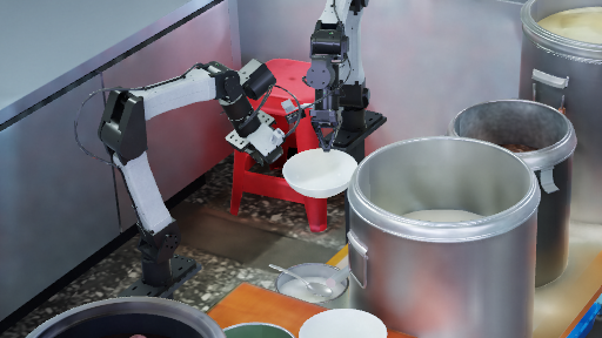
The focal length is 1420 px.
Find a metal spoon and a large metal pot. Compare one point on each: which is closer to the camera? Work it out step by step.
Metal spoon: pixel (314, 289), depth ≈ 310.5 cm
Large metal pot: pixel (428, 231), depth ≈ 272.4 cm
Depths: 272.4 < 310.5
Answer: large metal pot
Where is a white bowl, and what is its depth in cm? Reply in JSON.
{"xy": [334, 170], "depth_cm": 331.4}
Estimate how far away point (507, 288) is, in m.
2.823
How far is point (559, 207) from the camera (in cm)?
313.3
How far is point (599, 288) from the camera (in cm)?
319.4
